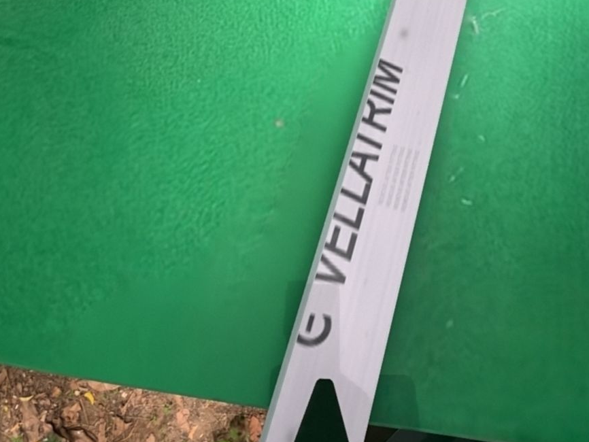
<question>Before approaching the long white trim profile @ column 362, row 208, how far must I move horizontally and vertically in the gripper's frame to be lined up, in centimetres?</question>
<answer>1.6 centimetres right and 3.6 centimetres up</answer>
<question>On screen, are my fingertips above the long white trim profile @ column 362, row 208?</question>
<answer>No</answer>
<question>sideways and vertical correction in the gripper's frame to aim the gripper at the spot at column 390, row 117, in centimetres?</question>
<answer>3.1 centimetres right and 7.3 centimetres up</answer>
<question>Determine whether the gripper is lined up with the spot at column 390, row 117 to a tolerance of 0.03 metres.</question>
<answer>No</answer>
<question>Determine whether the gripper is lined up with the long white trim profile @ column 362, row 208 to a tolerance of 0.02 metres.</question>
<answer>No</answer>
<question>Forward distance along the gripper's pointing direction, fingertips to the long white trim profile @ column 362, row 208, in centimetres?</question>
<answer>Roughly 6.1 centimetres</answer>
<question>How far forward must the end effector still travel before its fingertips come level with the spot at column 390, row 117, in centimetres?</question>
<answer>Roughly 8.8 centimetres</answer>
